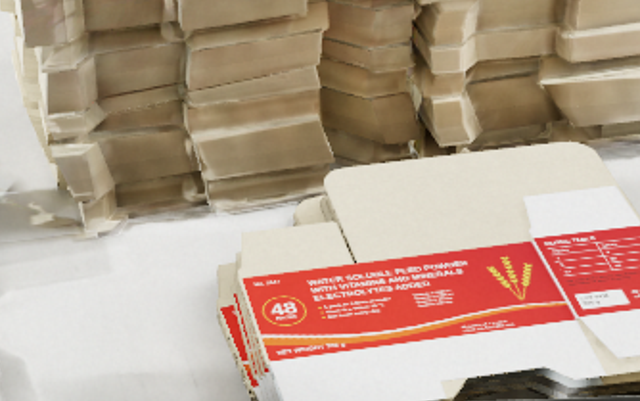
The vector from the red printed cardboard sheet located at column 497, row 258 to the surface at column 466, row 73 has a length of 0.2 meters.
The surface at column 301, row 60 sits 1.3 meters from the camera.
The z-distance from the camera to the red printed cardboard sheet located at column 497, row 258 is 1.2 meters.
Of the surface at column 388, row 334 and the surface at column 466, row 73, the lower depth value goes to the surface at column 388, row 334.
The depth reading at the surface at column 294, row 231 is 1.2 meters.
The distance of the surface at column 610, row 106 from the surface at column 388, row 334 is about 0.3 meters.
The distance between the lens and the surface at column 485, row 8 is 1.3 meters.
